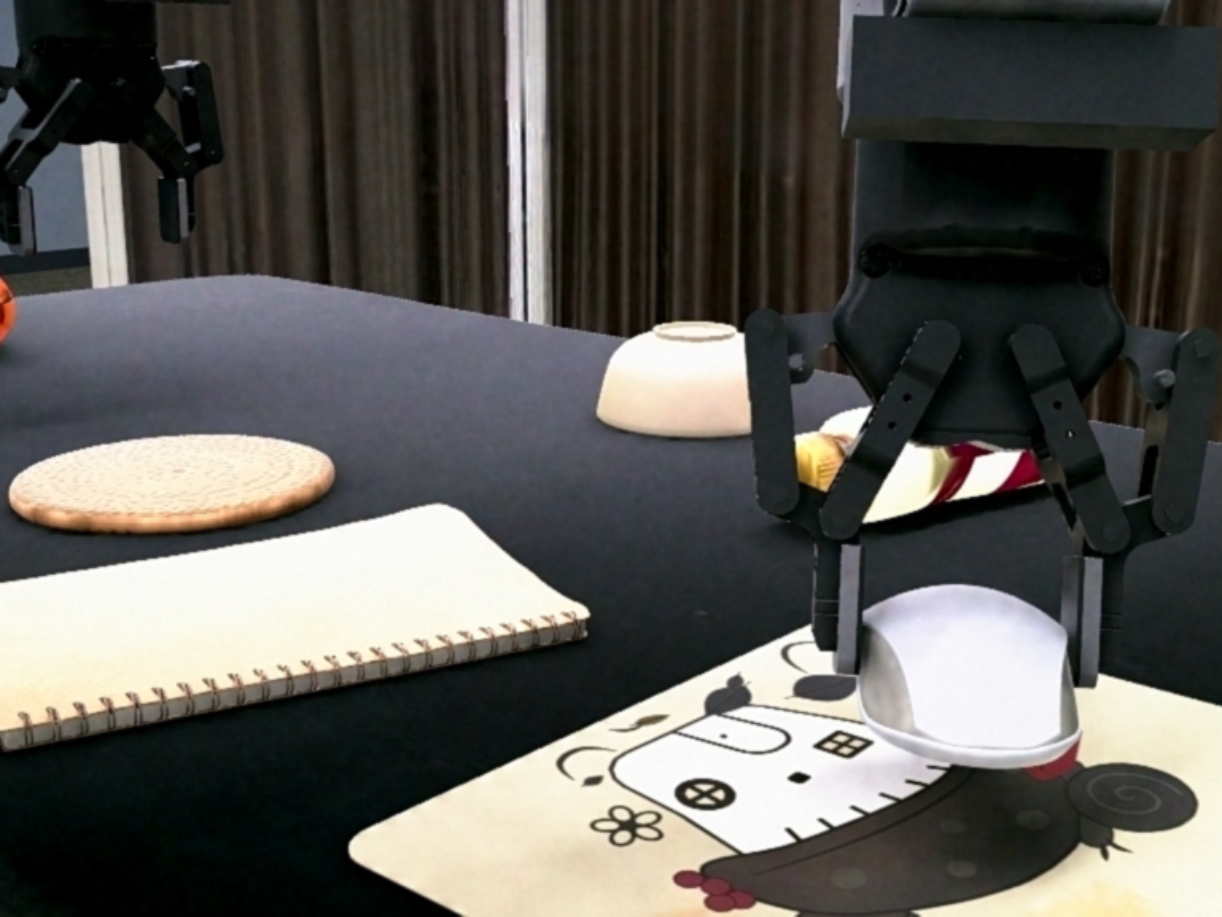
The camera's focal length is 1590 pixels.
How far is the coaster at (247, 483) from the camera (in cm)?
74.4
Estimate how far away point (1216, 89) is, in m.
0.390
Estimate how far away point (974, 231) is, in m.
0.433
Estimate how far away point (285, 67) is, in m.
1.751
